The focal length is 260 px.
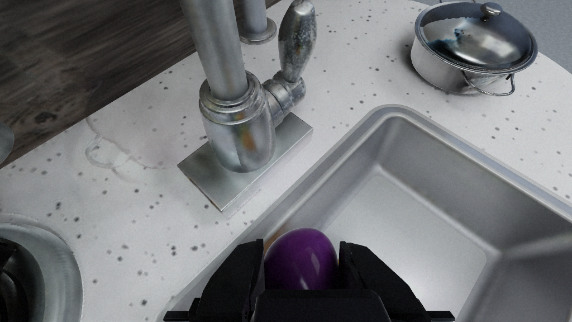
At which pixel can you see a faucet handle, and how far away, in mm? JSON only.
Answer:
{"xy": [291, 86], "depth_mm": 172}

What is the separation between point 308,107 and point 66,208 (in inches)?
7.85

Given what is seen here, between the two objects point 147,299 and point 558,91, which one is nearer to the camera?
point 147,299

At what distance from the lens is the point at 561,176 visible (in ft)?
0.629

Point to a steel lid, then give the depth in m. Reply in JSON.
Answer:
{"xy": [467, 26], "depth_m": 0.209}

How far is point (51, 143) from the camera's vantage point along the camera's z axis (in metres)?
0.212

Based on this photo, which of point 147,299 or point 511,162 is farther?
point 511,162

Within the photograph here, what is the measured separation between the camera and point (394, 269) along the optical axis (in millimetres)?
221

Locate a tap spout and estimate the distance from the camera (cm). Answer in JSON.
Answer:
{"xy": [215, 50], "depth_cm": 10.5}

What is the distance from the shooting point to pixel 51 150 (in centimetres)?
20.8

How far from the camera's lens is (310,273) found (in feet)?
0.373

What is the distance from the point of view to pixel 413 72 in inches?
9.73

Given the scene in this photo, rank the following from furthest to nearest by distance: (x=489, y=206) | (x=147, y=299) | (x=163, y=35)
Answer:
(x=163, y=35) > (x=489, y=206) > (x=147, y=299)

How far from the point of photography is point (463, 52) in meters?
0.203

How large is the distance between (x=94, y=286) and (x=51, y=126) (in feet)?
0.450

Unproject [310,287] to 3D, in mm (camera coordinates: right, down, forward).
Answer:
(11, 55, 111)

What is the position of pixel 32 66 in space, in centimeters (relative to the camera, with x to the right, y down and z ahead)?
(-17.5, -6.5, 17.7)

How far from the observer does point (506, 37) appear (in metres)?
0.203

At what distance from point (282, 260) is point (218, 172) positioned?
83 mm

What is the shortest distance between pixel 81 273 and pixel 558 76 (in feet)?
1.386

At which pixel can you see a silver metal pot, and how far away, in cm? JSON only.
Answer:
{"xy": [458, 81], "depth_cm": 21.7}
